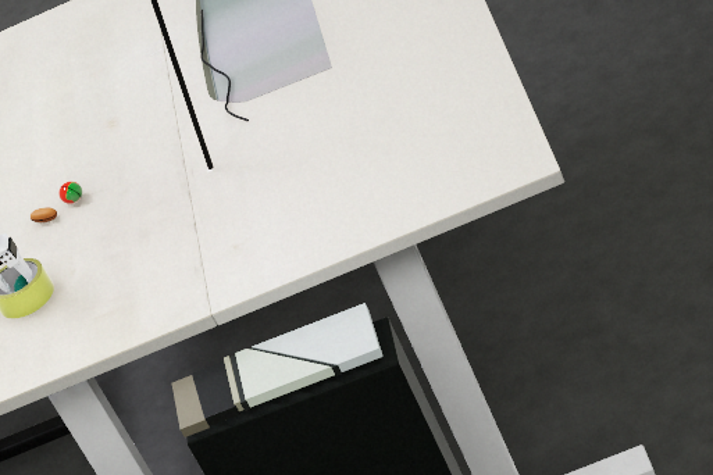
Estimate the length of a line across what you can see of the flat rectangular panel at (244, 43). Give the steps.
Actual span ≈ 22.2 cm
Edge pixels: (202, 56), (317, 21)
Apparent span = √((317 - 202)² + (56 - 21)²) = 120 px
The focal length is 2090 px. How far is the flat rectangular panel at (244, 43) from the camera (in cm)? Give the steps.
Distance = focal length · actual span / apparent span = 2090 · 22.2 / 120 = 386.6 cm
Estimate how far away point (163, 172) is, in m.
3.530
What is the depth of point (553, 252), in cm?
418.9
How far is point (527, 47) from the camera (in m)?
4.761
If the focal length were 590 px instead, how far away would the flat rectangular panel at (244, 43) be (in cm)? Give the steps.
Distance = focal length · actual span / apparent span = 590 · 22.2 / 120 = 109.2 cm
